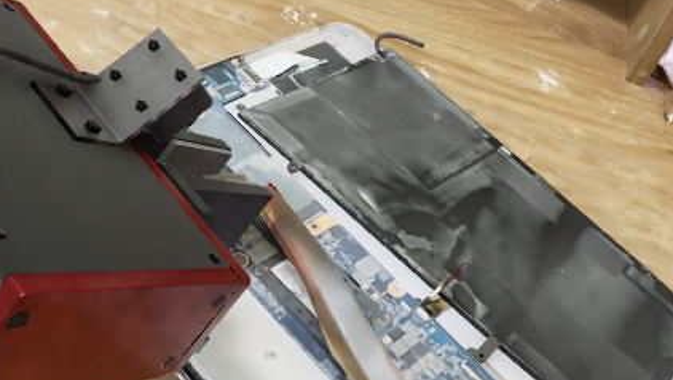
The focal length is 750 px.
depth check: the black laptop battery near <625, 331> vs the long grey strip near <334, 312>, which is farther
The black laptop battery
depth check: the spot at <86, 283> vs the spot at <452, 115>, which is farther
The spot at <452, 115>
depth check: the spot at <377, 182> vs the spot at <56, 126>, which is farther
The spot at <377, 182>
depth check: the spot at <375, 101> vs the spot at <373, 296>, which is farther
The spot at <375, 101>
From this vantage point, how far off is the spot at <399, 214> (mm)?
392mm
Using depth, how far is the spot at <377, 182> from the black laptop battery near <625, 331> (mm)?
151mm
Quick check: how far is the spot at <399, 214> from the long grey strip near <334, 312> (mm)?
89mm
